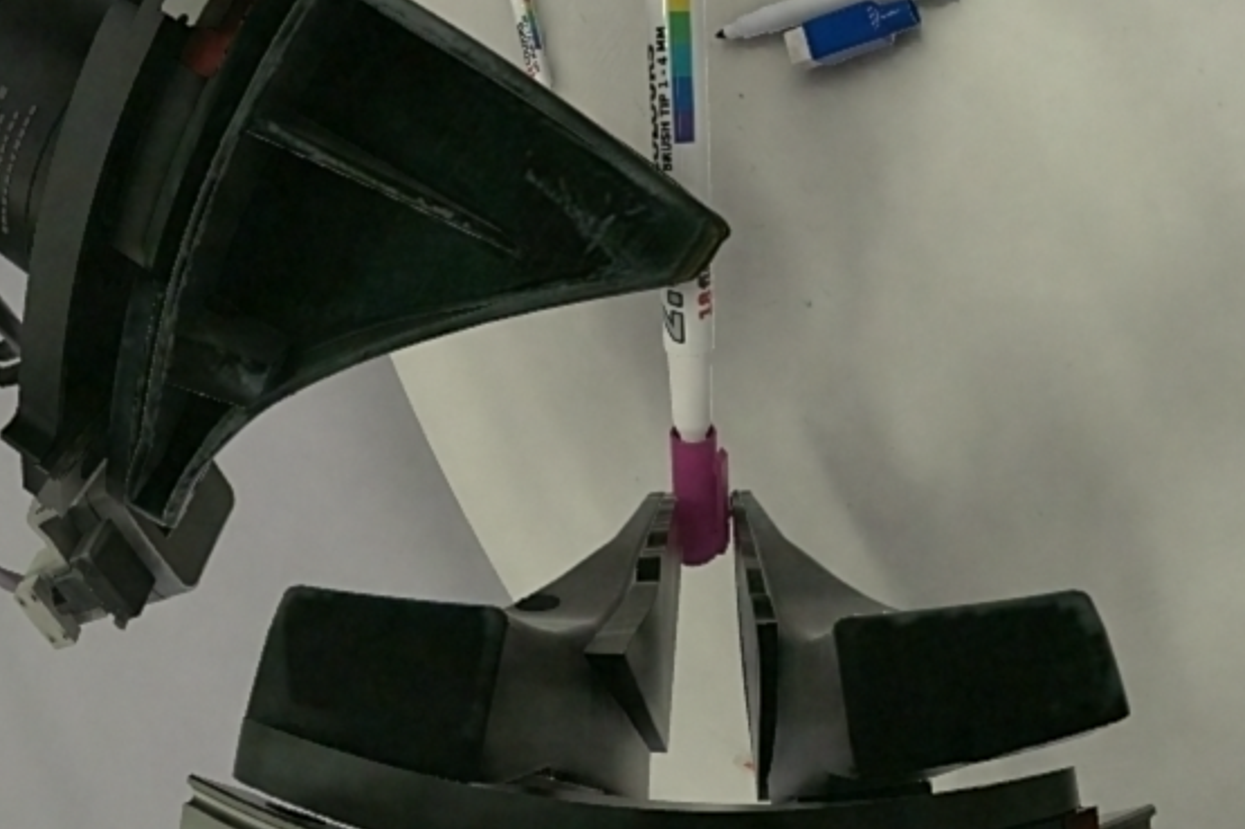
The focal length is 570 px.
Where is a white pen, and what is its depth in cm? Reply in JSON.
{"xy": [686, 79], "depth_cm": 8.6}
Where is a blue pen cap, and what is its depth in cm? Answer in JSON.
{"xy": [852, 21], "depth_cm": 12.9}
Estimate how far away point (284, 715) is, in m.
0.029
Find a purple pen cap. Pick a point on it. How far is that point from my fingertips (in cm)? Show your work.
Where the fingertips would meet: at (702, 485), depth ≈ 14.3 cm
Purple pen cap: at (706, 511), depth ≈ 13.8 cm
Ahead = object depth - fingertip depth = 13.8 - 14.3 = -0.5 cm
Right of the fingertips ≈ 0.1 cm
Down from the fingertips ≈ 0.6 cm
Straight-line distance = √(ahead² + right² + down²) = √((-0.5)² + 0.1² + 0.6²) = 0.8 cm
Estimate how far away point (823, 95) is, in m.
0.158
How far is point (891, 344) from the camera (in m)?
0.175
